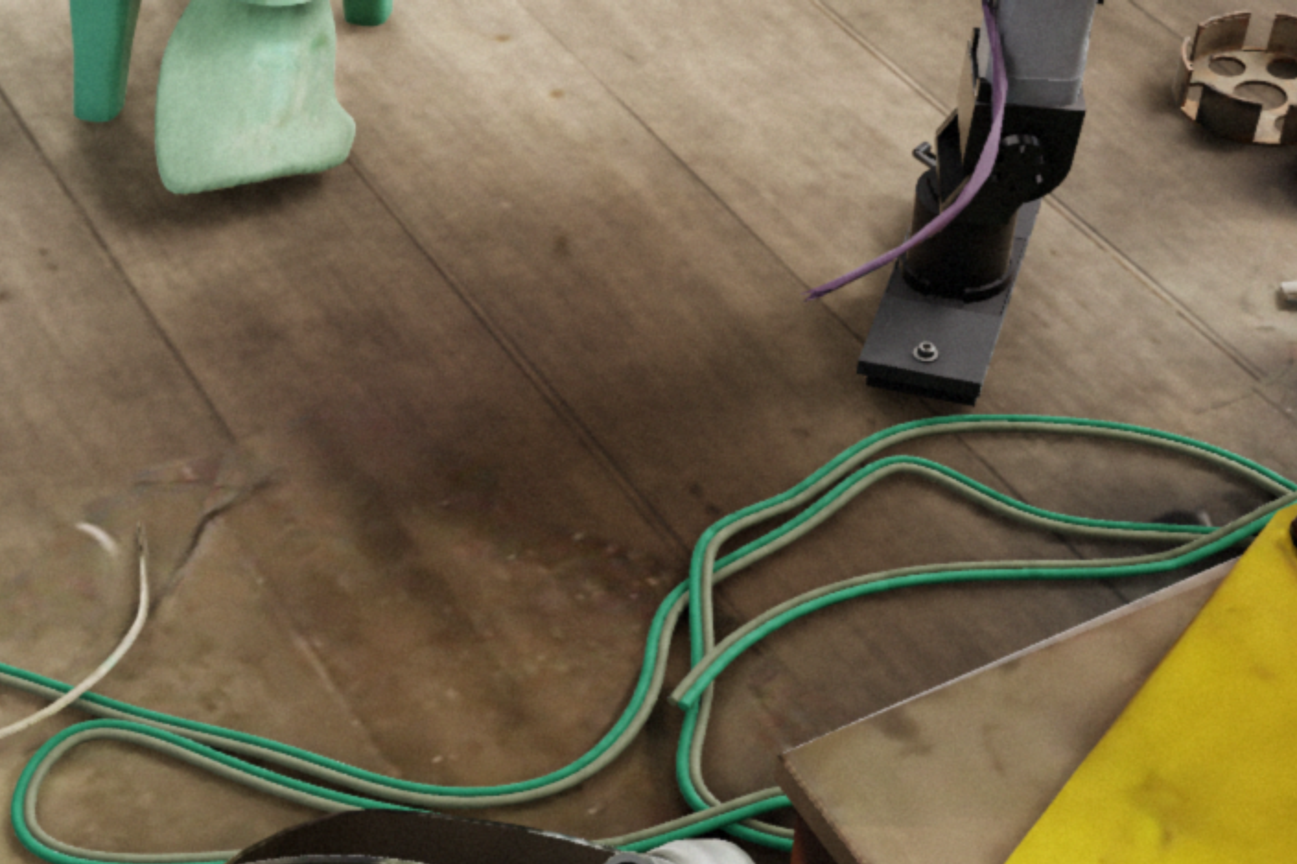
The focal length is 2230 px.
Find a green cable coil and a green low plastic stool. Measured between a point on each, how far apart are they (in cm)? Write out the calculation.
Green cable coil: at (140, 732), depth ≈ 120.0 cm
Green low plastic stool: at (255, 91), depth ≈ 148.6 cm
Offset across the image ≈ 42.6 cm
Depth offset = 148.6 - 120.0 = 28.6 cm
Total distance = √(offset across the image² + depth offset²) = √(42.6² + 28.6²) = 51.3 cm
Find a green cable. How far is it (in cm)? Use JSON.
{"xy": [737, 640], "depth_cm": 121.8}
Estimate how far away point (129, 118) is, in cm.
159.1
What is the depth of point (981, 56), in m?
1.277
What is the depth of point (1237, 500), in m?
1.277
